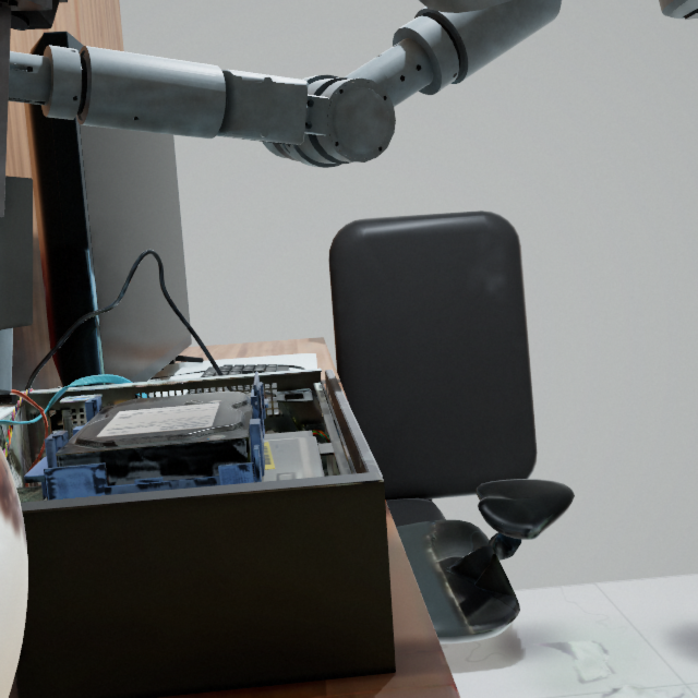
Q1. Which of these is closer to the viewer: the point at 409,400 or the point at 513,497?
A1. the point at 513,497

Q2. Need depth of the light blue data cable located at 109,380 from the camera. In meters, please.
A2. about 0.84 metres

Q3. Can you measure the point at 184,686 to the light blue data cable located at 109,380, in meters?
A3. about 0.44 metres

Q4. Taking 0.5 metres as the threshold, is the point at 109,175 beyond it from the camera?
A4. yes

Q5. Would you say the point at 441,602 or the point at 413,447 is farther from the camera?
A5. the point at 413,447

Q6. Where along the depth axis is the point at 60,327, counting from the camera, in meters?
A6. about 1.01 metres

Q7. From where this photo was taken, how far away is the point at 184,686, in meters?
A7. about 0.45 metres

